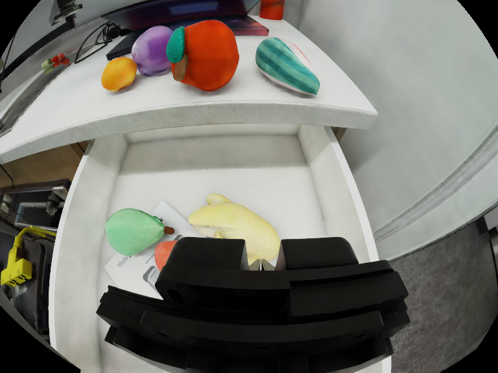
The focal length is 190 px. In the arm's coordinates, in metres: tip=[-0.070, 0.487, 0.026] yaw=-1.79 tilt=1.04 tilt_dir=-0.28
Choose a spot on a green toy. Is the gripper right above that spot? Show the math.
Green toy: at (148, 228)
Where the gripper would land: (252, 273)
Gap right in the picture ≈ -0.138 m
Gap up in the picture ≈ 0.039 m
Picture right, in the arm's axes = (cos(yaw), sin(yaw)) = (cos(-1.79), sin(-1.79)) = (-0.217, -0.976)
Picture up, in the arm's axes = (-sin(yaw), cos(yaw)) = (0.976, -0.217)
Move = gap right * picture right + gap up * picture up = -0.138 * (-0.217, -0.976) + 0.039 * (0.976, -0.217) = (0.068, 0.126) m
New position = tip + move = (-0.070, 0.487) + (0.068, 0.126) = (-0.002, 0.613) m
Distance to move = sqrt(0.068^2 + 0.126^2) = 0.143 m
Lined up (within 0.02 m)? 0.143 >= 0.02, so no
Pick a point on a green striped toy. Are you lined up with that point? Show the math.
Green striped toy: at (273, 65)
Where the gripper would land: (252, 273)
Gap right in the picture ≈ 0.007 m
Gap up in the picture ≈ 0.180 m
Picture right, in the arm's axes = (cos(yaw), sin(yaw)) = (cos(-1.79), sin(-1.79)) = (-0.217, -0.976)
Picture up, in the arm's axes = (-sin(yaw), cos(yaw)) = (0.976, -0.217)
Move = gap right * picture right + gap up * picture up = 0.007 * (-0.217, -0.976) + 0.180 * (0.976, -0.217) = (0.174, -0.046) m
New position = tip + move = (-0.070, 0.487) + (0.174, -0.046) = (0.104, 0.441) m
Distance to move = sqrt(0.174^2 + (-0.046)^2) = 0.180 m
Lined up (within 0.02 m)? 0.180 >= 0.02, so no
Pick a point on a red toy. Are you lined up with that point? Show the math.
Red toy: at (207, 55)
Where the gripper would land: (252, 273)
Gap right in the picture ≈ -0.056 m
Gap up in the picture ≈ 0.146 m
Picture right, in the arm's axes = (cos(yaw), sin(yaw)) = (cos(-1.79), sin(-1.79)) = (-0.217, -0.976)
Picture up, in the arm's axes = (-sin(yaw), cos(yaw)) = (0.976, -0.217)
Move = gap right * picture right + gap up * picture up = -0.056 * (-0.217, -0.976) + 0.146 * (0.976, -0.217) = (0.155, 0.023) m
New position = tip + move = (-0.070, 0.487) + (0.155, 0.023) = (0.085, 0.510) m
Distance to move = sqrt(0.155^2 + 0.023^2) = 0.157 m
Lined up (within 0.02 m)? 0.157 >= 0.02, so no
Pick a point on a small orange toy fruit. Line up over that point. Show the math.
Small orange toy fruit: at (125, 69)
Where the gripper would land: (252, 273)
Gap right in the picture ≈ -0.170 m
Gap up in the picture ≈ 0.181 m
Picture right, in the arm's axes = (cos(yaw), sin(yaw)) = (cos(-1.79), sin(-1.79)) = (-0.217, -0.976)
Picture up, in the arm's axes = (-sin(yaw), cos(yaw)) = (0.976, -0.217)
Move = gap right * picture right + gap up * picture up = -0.170 * (-0.217, -0.976) + 0.181 * (0.976, -0.217) = (0.214, 0.127) m
New position = tip + move = (-0.070, 0.487) + (0.214, 0.127) = (0.144, 0.614) m
Distance to move = sqrt(0.214^2 + 0.127^2) = 0.249 m
Lined up before the move (within 0.02 m)? 0.249 >= 0.02, so no
